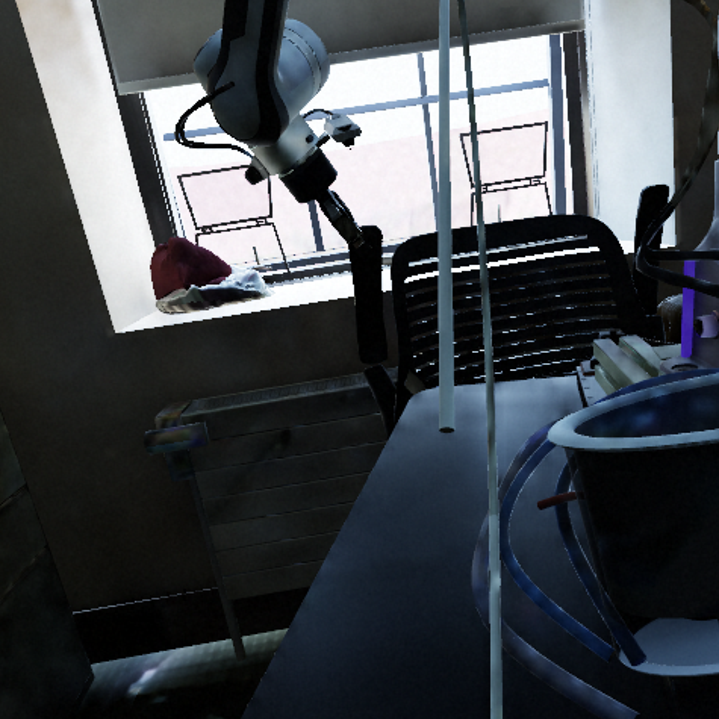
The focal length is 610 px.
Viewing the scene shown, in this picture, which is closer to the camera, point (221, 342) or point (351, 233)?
point (351, 233)

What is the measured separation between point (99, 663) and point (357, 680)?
58.73 inches

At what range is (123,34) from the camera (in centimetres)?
156.8

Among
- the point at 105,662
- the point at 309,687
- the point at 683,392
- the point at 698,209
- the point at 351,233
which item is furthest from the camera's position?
the point at 105,662

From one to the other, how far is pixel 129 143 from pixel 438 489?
1569mm

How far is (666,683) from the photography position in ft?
0.684

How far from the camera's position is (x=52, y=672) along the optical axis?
4.067 ft

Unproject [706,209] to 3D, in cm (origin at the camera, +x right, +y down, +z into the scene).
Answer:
(74.8, -32.0, 126.3)

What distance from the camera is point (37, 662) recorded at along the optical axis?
120.0 cm

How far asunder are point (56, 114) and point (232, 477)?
31.04 inches

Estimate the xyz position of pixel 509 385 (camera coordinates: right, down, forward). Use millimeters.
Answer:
(157, 28, 618)

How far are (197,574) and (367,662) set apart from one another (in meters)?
1.281

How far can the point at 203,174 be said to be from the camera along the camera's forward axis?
1714 millimetres

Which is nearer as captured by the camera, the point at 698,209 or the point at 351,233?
the point at 351,233

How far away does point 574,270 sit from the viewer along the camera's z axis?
3.715 feet

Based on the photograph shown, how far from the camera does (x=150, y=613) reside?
1.457 meters

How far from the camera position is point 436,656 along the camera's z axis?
264mm
